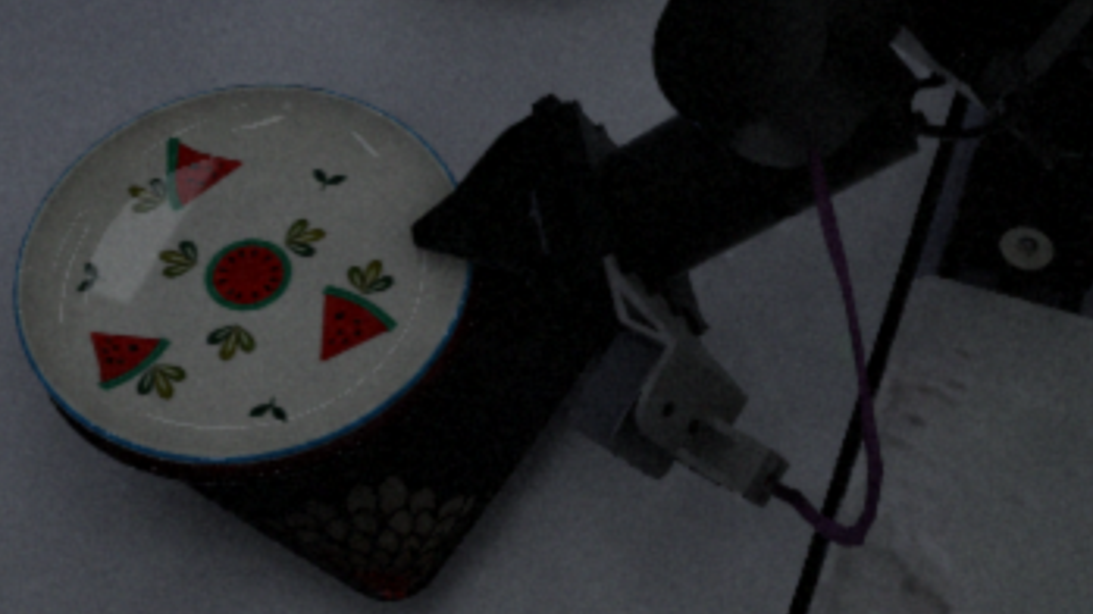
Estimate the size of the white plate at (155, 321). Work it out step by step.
True size ≈ 17.7 cm
Edge pixels: (16, 318), (413, 242)
Apparent size = √((413 - 16)² + (318 - 242)²) = 404 px
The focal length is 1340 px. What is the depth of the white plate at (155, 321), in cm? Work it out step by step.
Depth = focal length · true size / apparent size = 1340 · 17.7 / 404 = 58.7 cm
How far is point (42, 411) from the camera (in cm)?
67.7
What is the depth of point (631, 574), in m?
0.613
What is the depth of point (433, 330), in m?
0.572
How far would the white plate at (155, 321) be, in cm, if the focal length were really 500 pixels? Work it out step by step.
Depth = focal length · true size / apparent size = 500 · 17.7 / 404 = 21.9 cm
